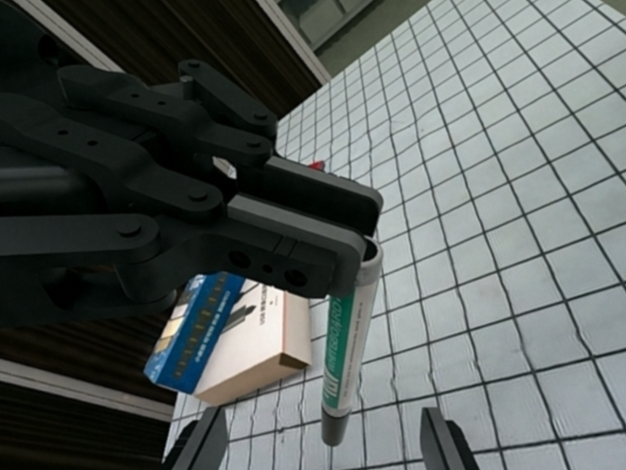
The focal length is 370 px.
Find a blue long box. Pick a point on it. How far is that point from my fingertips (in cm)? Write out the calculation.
Where the fingertips would meet: at (324, 415), depth ≈ 16.8 cm
Blue long box: at (197, 304), depth ≈ 46.9 cm
Forward = object depth − fingertip depth = 46.9 − 16.8 = 30.1 cm
Right of the fingertips ≈ -17.4 cm
Down from the fingertips ≈ -2.4 cm
Straight-line distance = √(forward² + right² + down²) = √(30.1² + (-17.4)² + (-2.4)²) = 34.9 cm
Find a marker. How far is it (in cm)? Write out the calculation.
Location: (344, 356)
Edge pixels: (327, 321), (368, 330)
Apparent size = √((368 − 327)² + (330 − 321)²) = 42 px
True size ≈ 1.5 cm
Depth = focal length × true size ÷ apparent size = 370 × 1.5 ÷ 42 = 13.2 cm
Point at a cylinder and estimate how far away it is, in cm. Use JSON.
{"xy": [335, 436], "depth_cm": 20.0}
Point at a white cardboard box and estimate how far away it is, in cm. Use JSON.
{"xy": [279, 349], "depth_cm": 39.5}
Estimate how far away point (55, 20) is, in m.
0.925
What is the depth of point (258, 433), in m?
0.415
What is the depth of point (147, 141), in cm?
11.2
